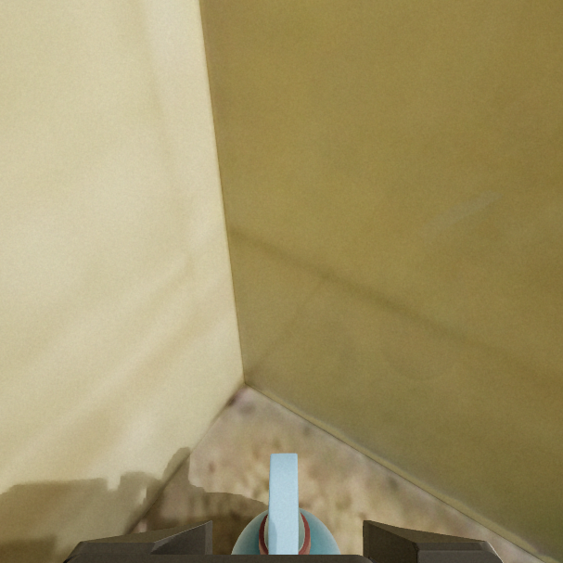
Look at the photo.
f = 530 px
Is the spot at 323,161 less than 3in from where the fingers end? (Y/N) N
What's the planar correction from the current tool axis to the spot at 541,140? right: 4.0in, up: 5.8in
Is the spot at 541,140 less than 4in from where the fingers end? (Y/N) N
